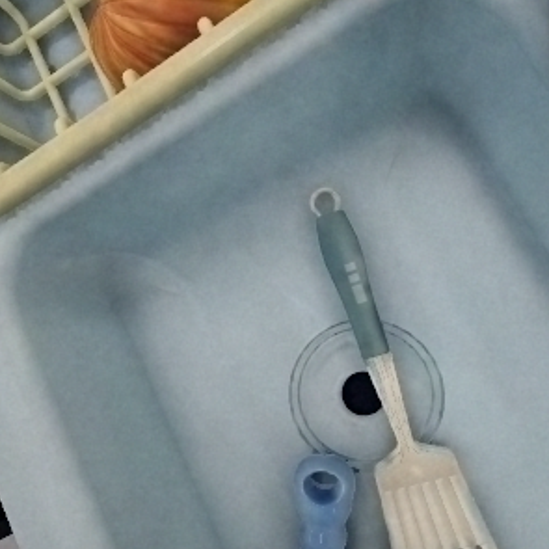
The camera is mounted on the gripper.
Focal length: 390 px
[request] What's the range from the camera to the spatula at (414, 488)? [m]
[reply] Approximately 0.145 m.
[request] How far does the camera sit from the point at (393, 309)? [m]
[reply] Approximately 0.158 m.
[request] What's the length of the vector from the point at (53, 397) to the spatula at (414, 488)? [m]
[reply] Approximately 0.136 m.
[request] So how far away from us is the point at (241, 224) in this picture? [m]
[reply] Approximately 0.170 m.
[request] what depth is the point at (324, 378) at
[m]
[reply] Approximately 0.165 m.
